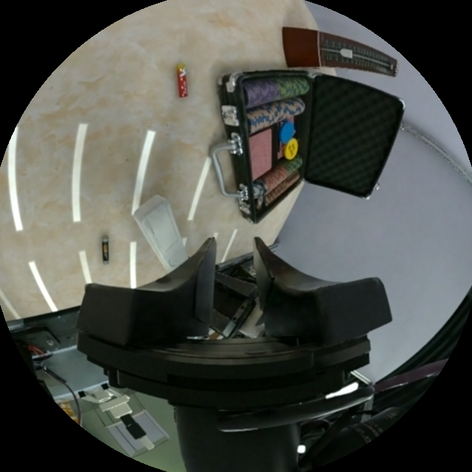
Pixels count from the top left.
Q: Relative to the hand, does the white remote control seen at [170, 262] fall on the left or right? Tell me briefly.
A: Looks like left.
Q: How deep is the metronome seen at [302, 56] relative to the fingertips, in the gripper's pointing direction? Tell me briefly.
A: Approximately 27.1 cm.
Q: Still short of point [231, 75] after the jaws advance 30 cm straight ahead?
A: No.
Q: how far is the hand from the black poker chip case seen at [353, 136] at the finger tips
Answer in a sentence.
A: The black poker chip case seen at [353, 136] is 37.8 cm away.
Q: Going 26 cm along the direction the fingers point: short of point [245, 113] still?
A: No.
